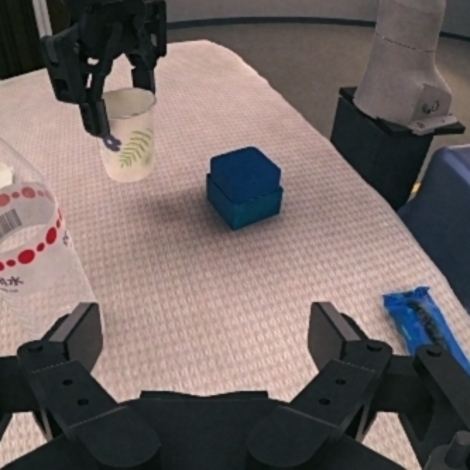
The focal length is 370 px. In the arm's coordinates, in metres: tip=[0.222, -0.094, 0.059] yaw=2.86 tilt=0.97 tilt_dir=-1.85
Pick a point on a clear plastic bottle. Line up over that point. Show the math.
Clear plastic bottle: pixel (13, 250)
Spot straight below the gripper: (207, 420)
Offset right in the image ≈ -0.107 m
Offset up in the image ≈ 0.046 m
Image right, in the arm's axes = (cos(yaw), sin(yaw)) = (cos(2.86), sin(2.86)) = (-0.961, 0.278)
Image up, in the arm's axes = (-sin(yaw), cos(yaw)) = (-0.278, -0.961)
Move = offset right × image right + offset up × image up = -0.107 × (-0.961, 0.278) + 0.046 × (-0.278, -0.961) = (0.090, -0.074) m
New position = tip + move = (0.222, -0.094) + (0.090, -0.074) = (0.312, -0.168) m
Length of the move = √(0.090² + (-0.074)²) = 0.117 m
Lined up already (within 0.02 m)? 0.117 ≥ 0.02, so no
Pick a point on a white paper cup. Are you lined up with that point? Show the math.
White paper cup: pixel (134, 119)
Spot straight below the gripper: (207, 420)
Offset right in the image ≈ -0.063 m
Offset up in the image ≈ 0.217 m
Image right, in the arm's axes = (cos(yaw), sin(yaw)) = (cos(2.86), sin(2.86)) = (-0.961, 0.278)
Image up, in the arm's axes = (-sin(yaw), cos(yaw)) = (-0.278, -0.961)
Move = offset right × image right + offset up × image up = -0.063 × (-0.961, 0.278) + 0.217 × (-0.278, -0.961) = (0.000, -0.226) m
New position = tip + move = (0.222, -0.094) + (0.000, -0.226) = (0.222, -0.320) m
Length of the move = √(0.000² + (-0.226)²) = 0.226 m
Lined up (within 0.02 m)? 0.226 ≥ 0.02, so no
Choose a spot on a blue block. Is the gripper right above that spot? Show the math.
Blue block: pixel (246, 203)
Spot straight below the gripper: (207, 420)
Offset right in the image ≈ 0.040 m
Offset up in the image ≈ 0.207 m
Image right, in the arm's axes = (cos(yaw), sin(yaw)) = (cos(2.86), sin(2.86)) = (-0.961, 0.278)
Image up, in the arm's axes = (-sin(yaw), cos(yaw)) = (-0.278, -0.961)
Move = offset right × image right + offset up × image up = 0.040 × (-0.961, 0.278) + 0.207 × (-0.278, -0.961) = (-0.096, -0.188) m
New position = tip + move = (0.222, -0.094) + (-0.096, -0.188) = (0.126, -0.282) m
Length of the move = √((-0.096)² + (-0.188)²) = 0.211 m
Lined up (within 0.02 m)? 0.211 ≥ 0.02, so no
